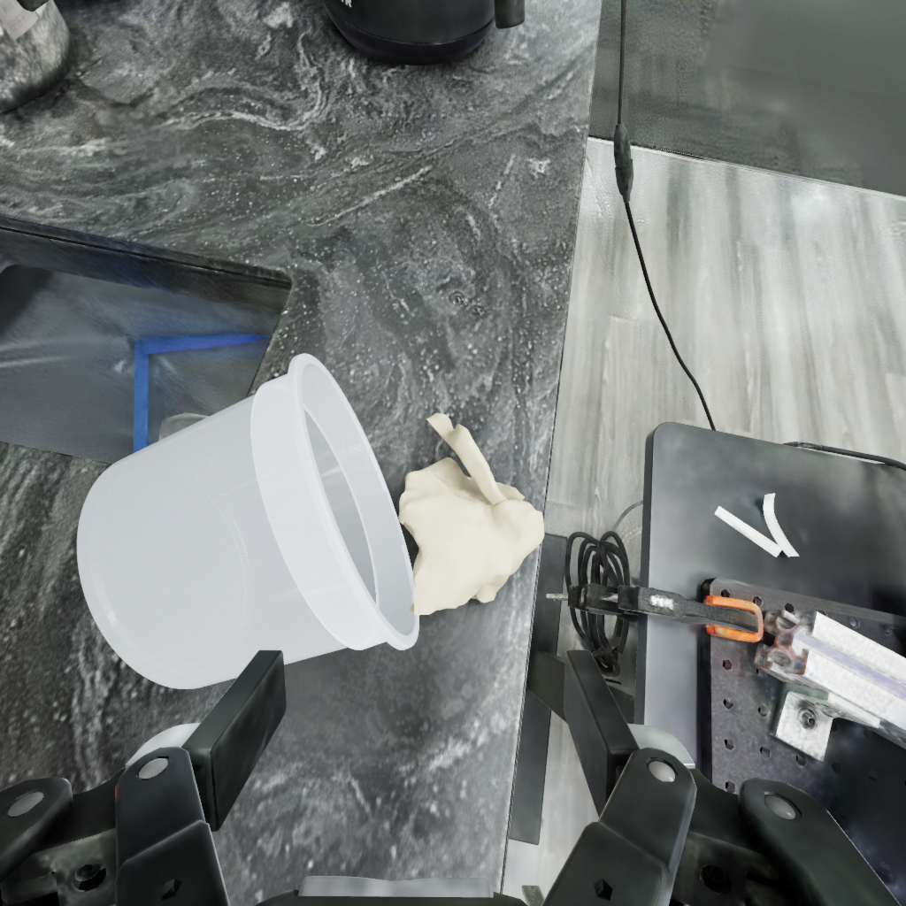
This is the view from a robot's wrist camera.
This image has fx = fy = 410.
Looking at this frame, how far are the fingertips from the crumpled paper seen at (468, 529)? Use inches. Answer: Approx. 2.2 inches
Looking at this frame, how far are the fingertips from point (656, 707)? Use inches. Answer: Approx. 10.2 inches
Looking at this frame, how far are the fingertips from point (319, 140)? Use inches. Answer: Approx. 14.4 inches
Looking at this frame, how far are the fingertips from point (893, 886)? Use inches. Answer: Approx. 15.1 inches
